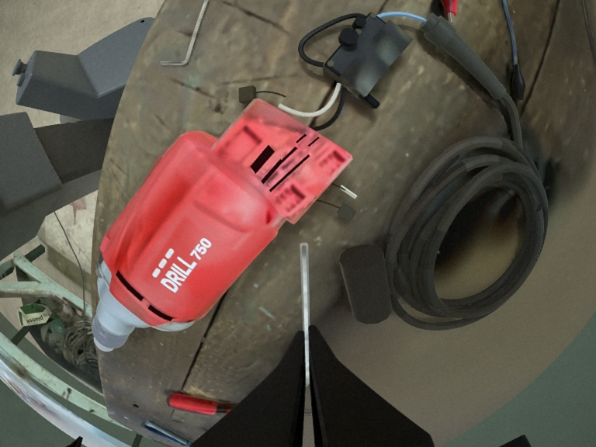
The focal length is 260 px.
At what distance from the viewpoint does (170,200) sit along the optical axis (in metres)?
0.116

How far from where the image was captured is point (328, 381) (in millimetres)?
58

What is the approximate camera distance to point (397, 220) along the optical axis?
0.172m

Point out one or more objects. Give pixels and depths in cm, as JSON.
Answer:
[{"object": "red drill motor housing", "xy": [226, 188], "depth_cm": 11.5}, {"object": "black trigger switch", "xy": [366, 34], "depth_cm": 12.4}, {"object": "black crocodile clip", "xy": [519, 83], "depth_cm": 13.1}]

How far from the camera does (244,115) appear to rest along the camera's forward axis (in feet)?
0.383

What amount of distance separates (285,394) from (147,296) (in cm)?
11.3

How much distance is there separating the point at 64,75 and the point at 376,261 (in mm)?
698

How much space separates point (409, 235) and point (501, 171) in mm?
87

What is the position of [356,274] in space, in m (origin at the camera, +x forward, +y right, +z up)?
(0.170, 0.039, -0.034)

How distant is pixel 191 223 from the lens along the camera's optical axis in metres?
0.119

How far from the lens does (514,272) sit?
7.71 inches

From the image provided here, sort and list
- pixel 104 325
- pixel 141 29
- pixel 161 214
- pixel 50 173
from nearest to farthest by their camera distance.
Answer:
1. pixel 161 214
2. pixel 104 325
3. pixel 50 173
4. pixel 141 29

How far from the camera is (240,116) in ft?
0.387

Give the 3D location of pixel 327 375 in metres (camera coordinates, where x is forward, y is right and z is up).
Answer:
(0.061, 0.008, -0.040)

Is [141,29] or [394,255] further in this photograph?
[141,29]

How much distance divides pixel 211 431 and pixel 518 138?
0.252 m

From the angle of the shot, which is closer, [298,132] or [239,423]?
[239,423]

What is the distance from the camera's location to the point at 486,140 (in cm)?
14.7
